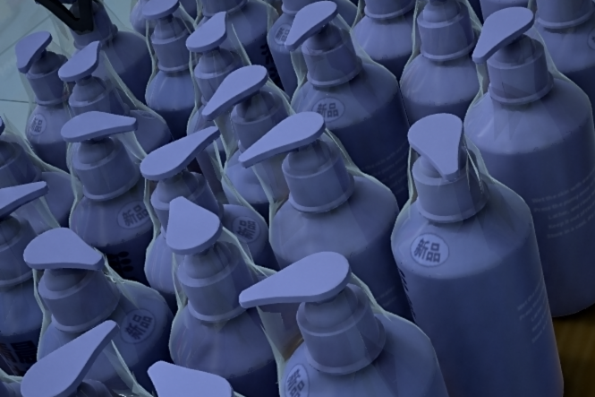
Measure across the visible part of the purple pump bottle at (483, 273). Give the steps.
Physical size: about 7.8 cm
Opposite edges: (407, 298), (539, 256)
Apparent size = sqrt((539 - 407)^2 + (298 - 256)^2) = 139 px
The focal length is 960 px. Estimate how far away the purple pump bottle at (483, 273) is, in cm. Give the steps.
Distance = focal length * physical size / apparent size = 960 * 7.8 / 139 = 53.9 cm
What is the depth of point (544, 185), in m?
0.595
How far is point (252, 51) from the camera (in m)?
0.803
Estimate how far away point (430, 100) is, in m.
0.650
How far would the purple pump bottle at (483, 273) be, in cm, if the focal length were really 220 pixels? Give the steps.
Distance = focal length * physical size / apparent size = 220 * 7.8 / 139 = 12.3 cm
